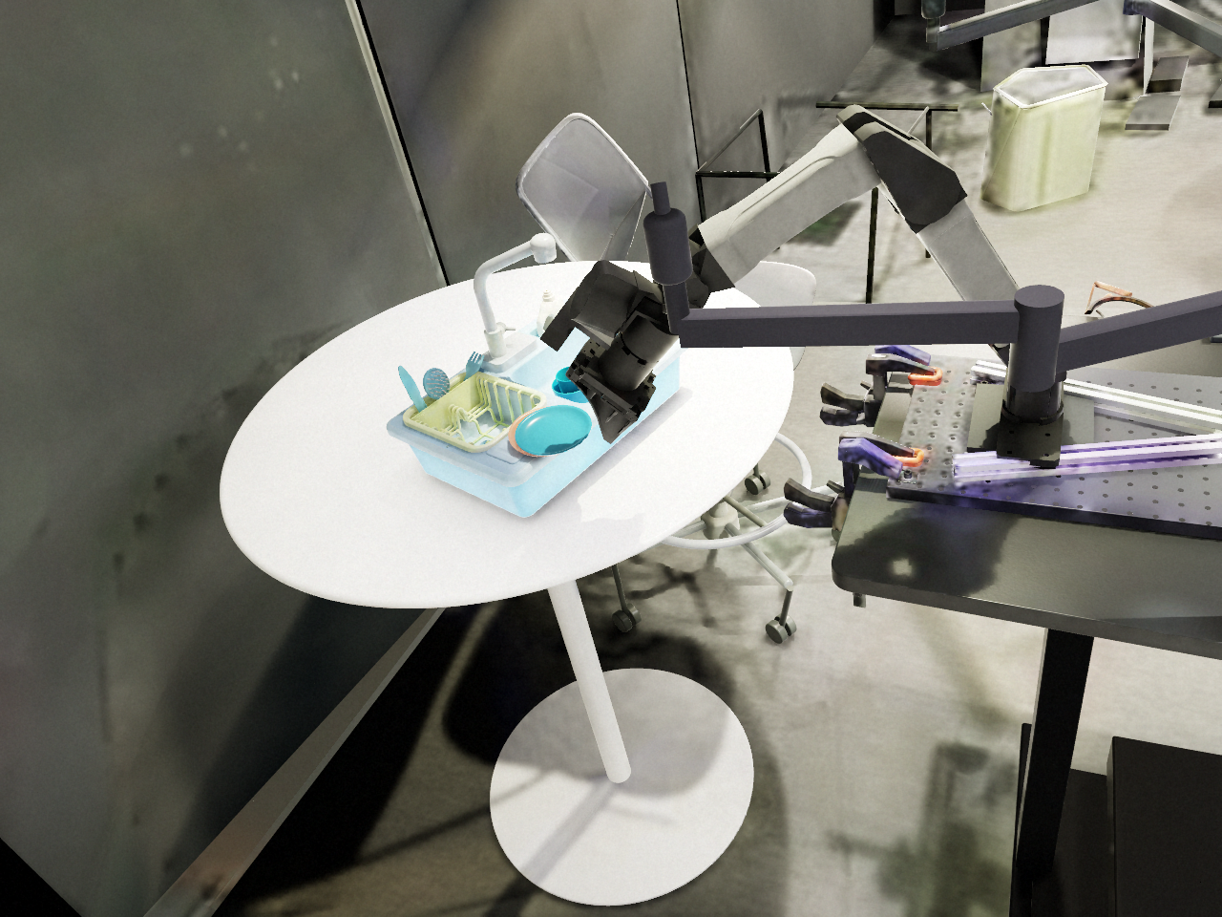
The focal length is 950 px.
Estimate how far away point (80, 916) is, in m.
2.006
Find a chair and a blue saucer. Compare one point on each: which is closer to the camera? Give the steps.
Chair: pixel (586, 187), depth: about 209.8 cm
Blue saucer: pixel (563, 437), depth: about 120.4 cm
Depths: 120.4 < 209.8
Closer: blue saucer
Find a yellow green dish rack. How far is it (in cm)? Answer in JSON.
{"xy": [453, 404], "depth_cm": 135.8}
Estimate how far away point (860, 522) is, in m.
1.145
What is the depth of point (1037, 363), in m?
0.672
